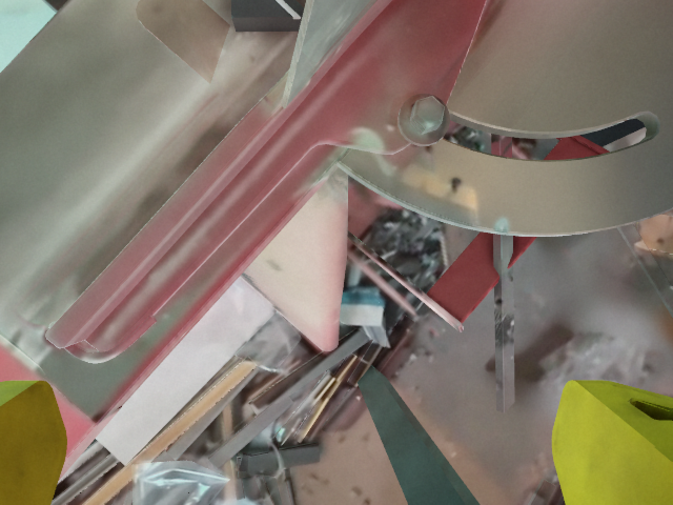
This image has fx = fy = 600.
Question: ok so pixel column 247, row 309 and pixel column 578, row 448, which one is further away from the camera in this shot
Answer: pixel column 247, row 309

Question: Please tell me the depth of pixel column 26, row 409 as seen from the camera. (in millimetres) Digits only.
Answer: 78

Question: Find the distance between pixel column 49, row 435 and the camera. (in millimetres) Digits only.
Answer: 84

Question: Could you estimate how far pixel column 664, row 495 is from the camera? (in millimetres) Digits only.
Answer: 60

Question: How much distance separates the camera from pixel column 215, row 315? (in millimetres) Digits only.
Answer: 1036

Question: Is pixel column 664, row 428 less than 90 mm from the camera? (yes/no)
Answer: Yes

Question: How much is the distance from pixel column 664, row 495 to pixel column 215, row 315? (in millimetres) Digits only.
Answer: 1009

